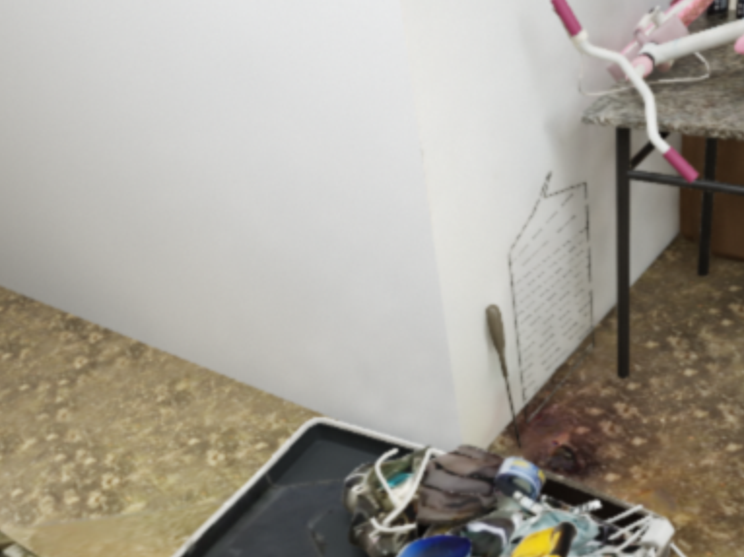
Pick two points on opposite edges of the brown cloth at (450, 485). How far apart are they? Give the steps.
True size ≈ 16.7 cm
Edge pixels: (419, 485), (495, 485)
Size in the image = 495 - 419 = 76 px
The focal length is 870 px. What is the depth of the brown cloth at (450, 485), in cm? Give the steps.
Depth = focal length * true size / size in the image = 870 * 16.7 / 76 = 191.2 cm
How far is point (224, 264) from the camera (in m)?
2.29
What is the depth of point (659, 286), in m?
2.62
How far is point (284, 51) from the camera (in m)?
1.71
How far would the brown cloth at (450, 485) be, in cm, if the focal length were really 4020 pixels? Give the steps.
Depth = focal length * true size / size in the image = 4020 * 16.7 / 76 = 883.3 cm
